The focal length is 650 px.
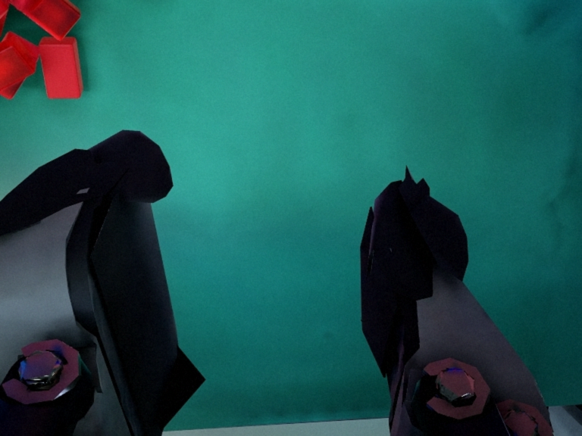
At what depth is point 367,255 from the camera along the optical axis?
0.117 meters

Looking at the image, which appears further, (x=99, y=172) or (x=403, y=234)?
(x=403, y=234)

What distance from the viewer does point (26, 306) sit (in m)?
0.082

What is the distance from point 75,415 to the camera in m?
0.075

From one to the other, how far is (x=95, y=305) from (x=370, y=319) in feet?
0.159

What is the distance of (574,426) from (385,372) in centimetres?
75.6

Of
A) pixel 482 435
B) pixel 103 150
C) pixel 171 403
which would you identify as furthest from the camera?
pixel 171 403

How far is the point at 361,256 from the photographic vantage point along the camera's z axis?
0.394 feet

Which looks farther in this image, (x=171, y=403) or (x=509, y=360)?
(x=171, y=403)

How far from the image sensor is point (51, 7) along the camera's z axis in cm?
21.5

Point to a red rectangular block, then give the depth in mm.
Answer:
[70,83], 235 mm

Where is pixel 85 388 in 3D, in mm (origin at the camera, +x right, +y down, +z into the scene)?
(-25, 20, 78)

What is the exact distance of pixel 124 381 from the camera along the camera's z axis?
10.2 cm

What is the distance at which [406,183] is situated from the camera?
4.68 inches

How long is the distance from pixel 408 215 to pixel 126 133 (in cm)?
5.1

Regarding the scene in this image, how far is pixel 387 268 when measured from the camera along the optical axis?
0.108 meters

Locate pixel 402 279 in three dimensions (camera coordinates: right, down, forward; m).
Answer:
(0.018, 0.010, 0.106)
